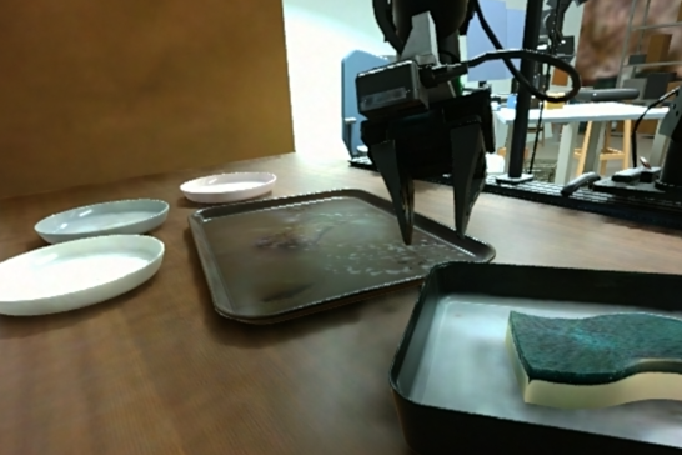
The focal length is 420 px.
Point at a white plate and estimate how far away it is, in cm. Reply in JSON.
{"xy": [249, 185], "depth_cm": 88.3}
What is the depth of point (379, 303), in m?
0.386
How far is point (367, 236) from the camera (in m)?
0.546
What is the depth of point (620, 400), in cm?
23.5
